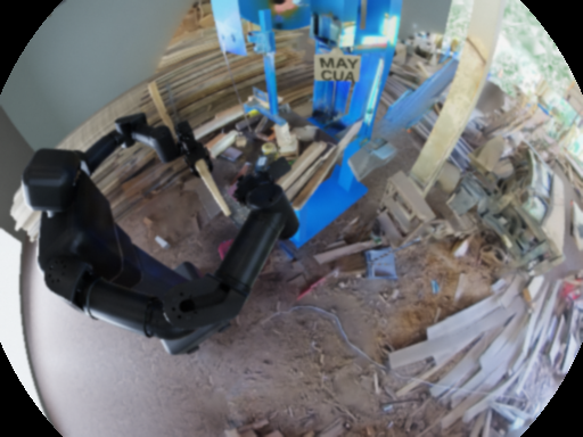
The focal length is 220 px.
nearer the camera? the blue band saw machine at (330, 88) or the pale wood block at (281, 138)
That would be the pale wood block.
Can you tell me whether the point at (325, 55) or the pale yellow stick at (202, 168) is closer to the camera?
It's the point at (325, 55).
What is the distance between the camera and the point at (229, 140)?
1004 millimetres, roughly.
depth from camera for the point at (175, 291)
Roughly 297 millimetres from the viewpoint.
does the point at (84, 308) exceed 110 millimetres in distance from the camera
Yes
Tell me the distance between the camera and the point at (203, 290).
That's 307 millimetres.
